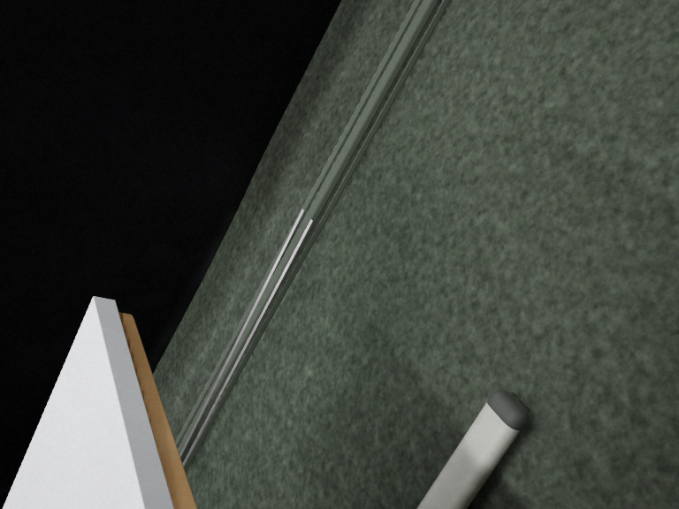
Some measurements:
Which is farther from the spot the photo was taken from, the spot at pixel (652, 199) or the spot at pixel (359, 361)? the spot at pixel (359, 361)
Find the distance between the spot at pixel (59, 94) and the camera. 4.1 feet
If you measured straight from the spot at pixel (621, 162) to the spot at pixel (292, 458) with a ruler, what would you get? 2.7 feet
